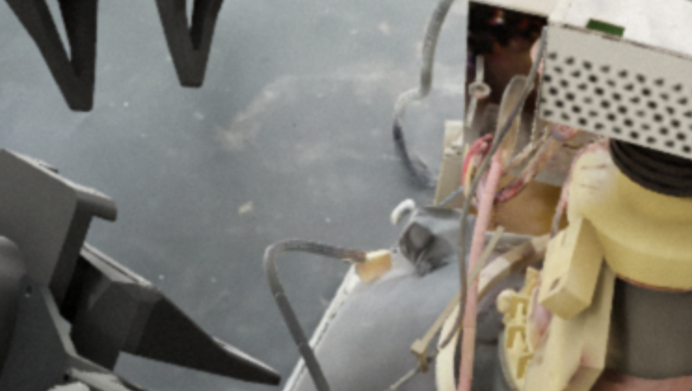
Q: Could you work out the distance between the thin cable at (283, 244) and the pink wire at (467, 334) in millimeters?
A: Roughly 115 millimeters.
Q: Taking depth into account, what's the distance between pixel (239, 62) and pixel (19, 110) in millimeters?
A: Roughly 132 millimeters.
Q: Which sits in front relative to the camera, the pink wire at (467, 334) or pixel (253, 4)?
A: The pink wire at (467, 334).
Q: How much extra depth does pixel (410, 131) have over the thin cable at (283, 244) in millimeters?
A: Roughly 276 millimeters.
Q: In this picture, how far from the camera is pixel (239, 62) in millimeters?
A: Roughly 1059 millimeters.
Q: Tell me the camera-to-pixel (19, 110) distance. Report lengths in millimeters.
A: Roughly 1019 millimeters.
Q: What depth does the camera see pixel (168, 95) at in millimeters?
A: Roughly 1036 millimeters.
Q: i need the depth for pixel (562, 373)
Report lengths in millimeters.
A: Roughly 622 millimeters.
